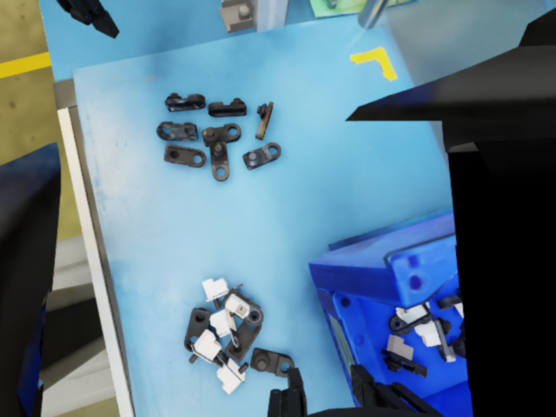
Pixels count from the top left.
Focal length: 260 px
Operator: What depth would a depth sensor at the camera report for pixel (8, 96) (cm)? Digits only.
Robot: 109.5
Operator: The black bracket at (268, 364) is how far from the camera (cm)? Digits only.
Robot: 27.7
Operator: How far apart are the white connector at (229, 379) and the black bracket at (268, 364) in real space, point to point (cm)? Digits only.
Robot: 4.3
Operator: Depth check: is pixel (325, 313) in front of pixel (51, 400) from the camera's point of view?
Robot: Yes
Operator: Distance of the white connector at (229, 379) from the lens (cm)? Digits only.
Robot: 27.0
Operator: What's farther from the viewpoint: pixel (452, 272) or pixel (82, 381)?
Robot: pixel (82, 381)
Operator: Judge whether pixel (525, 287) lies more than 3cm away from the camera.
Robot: No
